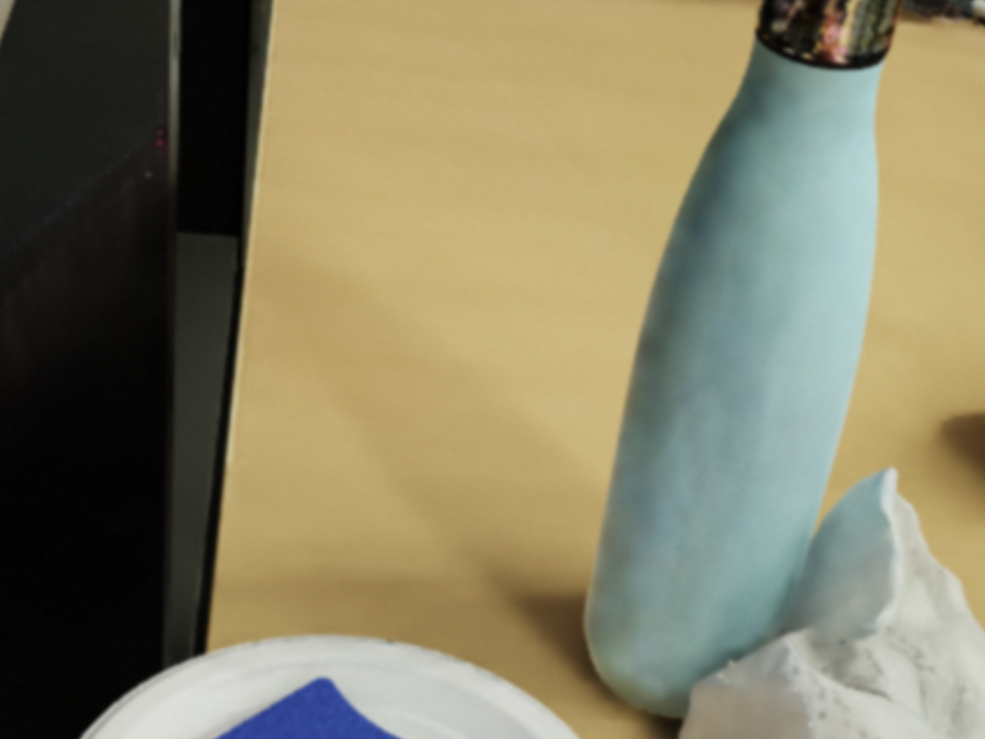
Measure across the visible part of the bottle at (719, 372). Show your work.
Physical size ≈ 6.6 cm
Edge pixels: (634, 352), (848, 402)
Size in pixels = sqrt((848 - 634)^2 + (402 - 352)^2) = 220 px
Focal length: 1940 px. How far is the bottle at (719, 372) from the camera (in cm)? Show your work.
Distance = focal length * physical size / size in pixels = 1940 * 6.6 / 220 = 58.2 cm
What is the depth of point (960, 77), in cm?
109.3
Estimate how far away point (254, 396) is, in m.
0.773
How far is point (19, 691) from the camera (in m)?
1.303
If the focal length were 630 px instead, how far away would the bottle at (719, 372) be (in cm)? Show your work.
Distance = focal length * physical size / size in pixels = 630 * 6.6 / 220 = 18.9 cm
